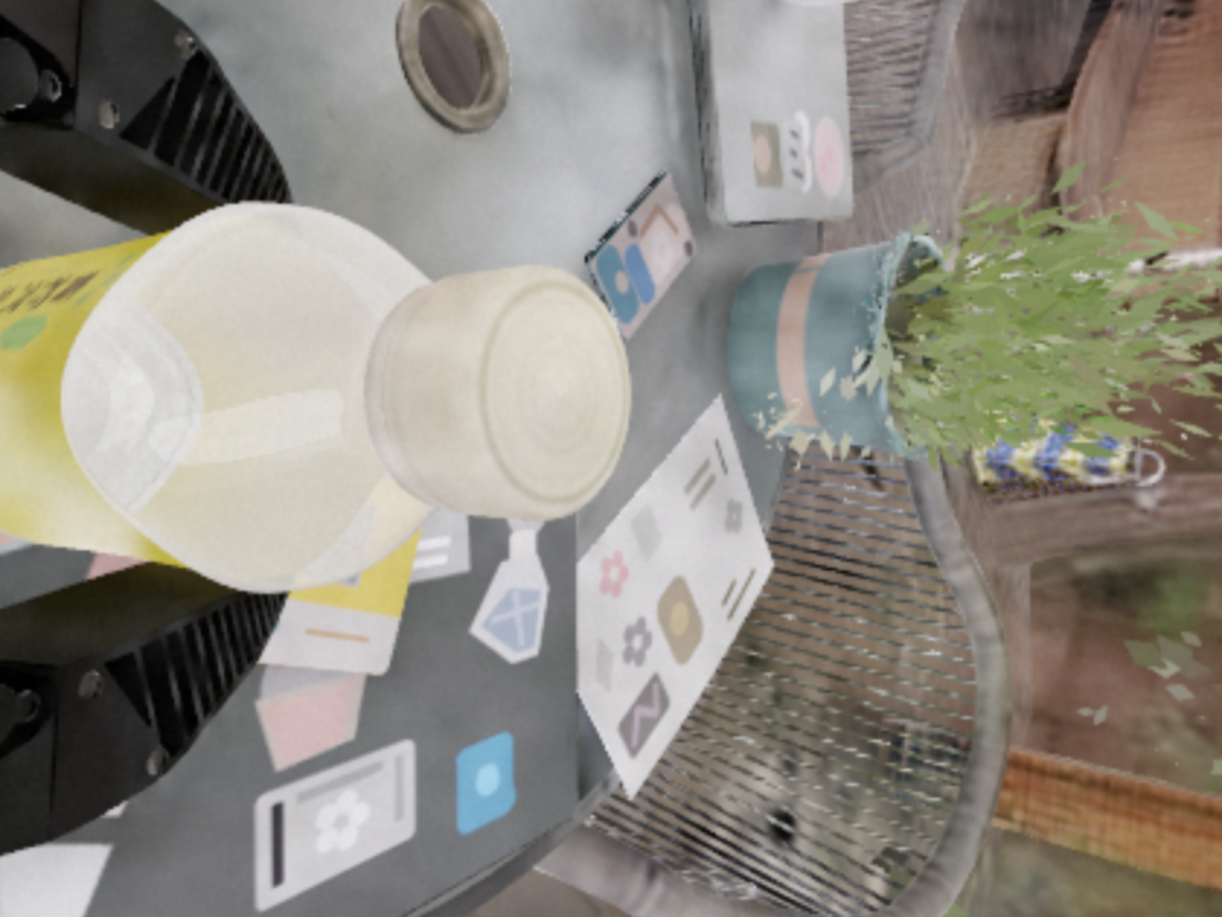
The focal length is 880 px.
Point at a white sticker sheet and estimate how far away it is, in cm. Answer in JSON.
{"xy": [656, 601], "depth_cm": 52.2}
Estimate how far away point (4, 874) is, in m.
0.234
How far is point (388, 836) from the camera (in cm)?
33.5
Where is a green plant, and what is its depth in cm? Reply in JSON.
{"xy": [903, 307], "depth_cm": 59.1}
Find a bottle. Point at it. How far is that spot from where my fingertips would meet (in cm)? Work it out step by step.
Where the fingertips would meet: pixel (255, 405), depth ≈ 17.9 cm
Bottle: pixel (257, 356), depth ≈ 11.1 cm
Forward = object depth - fingertip depth = 11.1 - 17.9 = -6.8 cm
Right of the fingertips ≈ 2.8 cm
Down from the fingertips ≈ -0.5 cm
Total distance = √(forward² + right² + down²) = √((-6.8)² + 2.8² + (-0.5)²) = 7.4 cm
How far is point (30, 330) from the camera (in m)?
0.138
